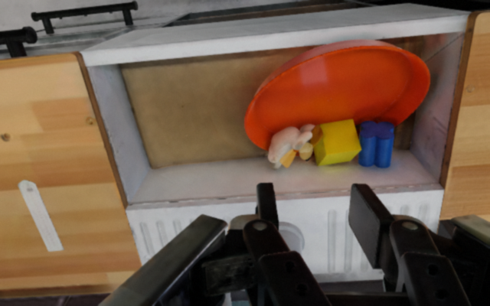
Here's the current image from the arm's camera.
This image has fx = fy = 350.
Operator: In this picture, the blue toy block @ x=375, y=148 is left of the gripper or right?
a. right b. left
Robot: a
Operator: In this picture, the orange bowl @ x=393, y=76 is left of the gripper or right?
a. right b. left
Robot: a
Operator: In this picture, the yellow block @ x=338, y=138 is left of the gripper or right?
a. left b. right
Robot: b
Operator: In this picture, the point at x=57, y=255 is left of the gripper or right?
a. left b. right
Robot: a
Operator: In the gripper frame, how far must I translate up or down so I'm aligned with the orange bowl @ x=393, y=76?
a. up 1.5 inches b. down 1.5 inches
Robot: a
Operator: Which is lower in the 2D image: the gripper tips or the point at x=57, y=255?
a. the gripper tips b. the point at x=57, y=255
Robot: b
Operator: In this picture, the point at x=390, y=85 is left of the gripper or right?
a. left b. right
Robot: b
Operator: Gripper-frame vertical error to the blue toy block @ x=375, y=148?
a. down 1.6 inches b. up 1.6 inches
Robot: a
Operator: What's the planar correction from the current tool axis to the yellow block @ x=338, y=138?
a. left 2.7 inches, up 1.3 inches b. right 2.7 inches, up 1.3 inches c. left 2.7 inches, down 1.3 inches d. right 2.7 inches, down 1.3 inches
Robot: d
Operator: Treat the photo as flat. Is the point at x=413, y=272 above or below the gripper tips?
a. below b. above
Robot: a
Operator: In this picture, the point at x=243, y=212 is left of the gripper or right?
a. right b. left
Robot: b
